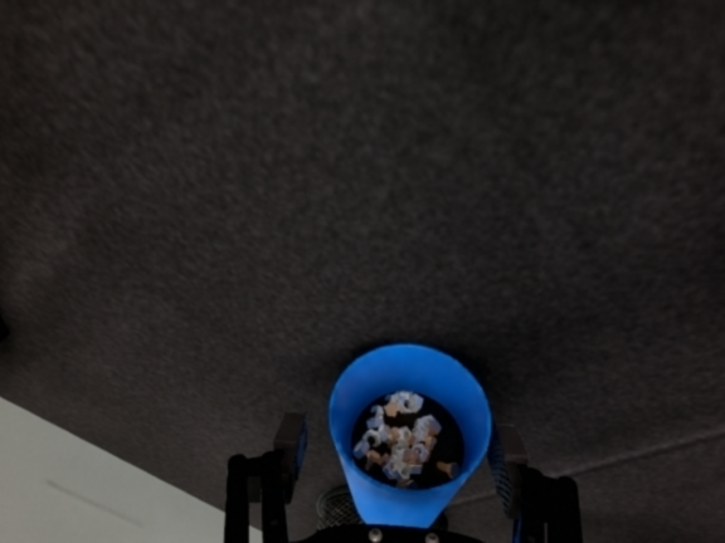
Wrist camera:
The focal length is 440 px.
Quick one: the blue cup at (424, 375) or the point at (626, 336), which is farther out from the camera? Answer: the blue cup at (424, 375)
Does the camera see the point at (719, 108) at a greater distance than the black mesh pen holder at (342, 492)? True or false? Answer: false
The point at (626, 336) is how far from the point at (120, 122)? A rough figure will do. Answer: 8 inches
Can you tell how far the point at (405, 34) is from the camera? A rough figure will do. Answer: 5 inches
